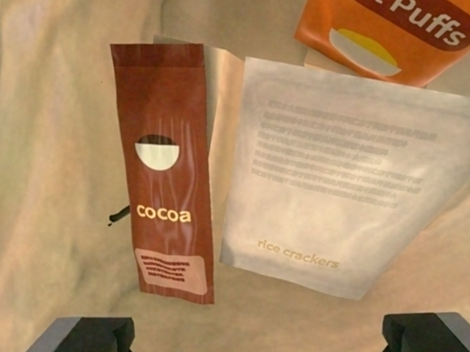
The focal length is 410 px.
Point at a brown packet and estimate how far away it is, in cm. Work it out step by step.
Position in the image: (160, 167)
Endpoints: (156, 43), (173, 297)
Apparent size = √((173 − 156)² + (297 − 43)²) = 255 px
Actual size ≈ 12.4 cm
Depth = focal length × actual size ÷ apparent size = 410 × 12.4 ÷ 255 = 19.9 cm
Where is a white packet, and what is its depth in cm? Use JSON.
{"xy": [320, 181], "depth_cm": 17.4}
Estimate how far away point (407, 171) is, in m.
0.161
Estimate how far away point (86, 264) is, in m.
0.202
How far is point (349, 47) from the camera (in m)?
0.279
